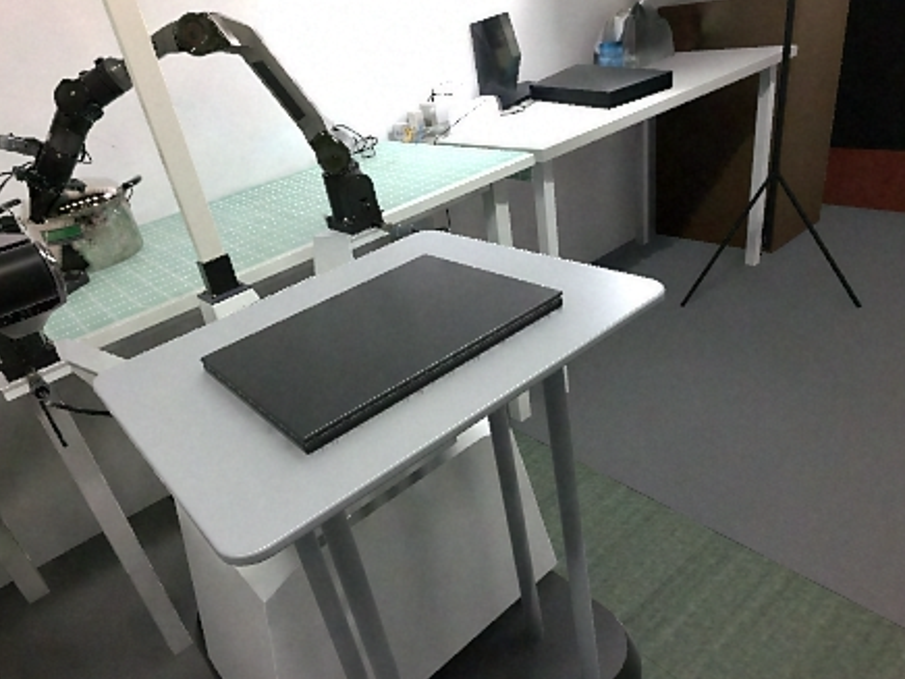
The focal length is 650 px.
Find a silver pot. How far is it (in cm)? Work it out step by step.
Pixel: (73, 233)
Edges: (93, 207), (120, 262)
Span in pixels = sqrt((120 - 93)^2 + (262 - 207)^2) = 61 px
Physical span: about 11.8 cm
Distance = focal length * physical span / span in pixels = 650 * 11.8 / 61 = 125.7 cm
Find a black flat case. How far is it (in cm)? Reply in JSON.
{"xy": [623, 88], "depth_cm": 175.8}
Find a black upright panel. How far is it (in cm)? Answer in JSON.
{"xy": [501, 63], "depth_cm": 202.3}
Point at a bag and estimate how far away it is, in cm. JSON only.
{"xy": [632, 25], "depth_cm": 219.6}
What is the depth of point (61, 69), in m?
1.418
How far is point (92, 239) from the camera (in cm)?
129.8
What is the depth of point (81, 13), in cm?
141.1
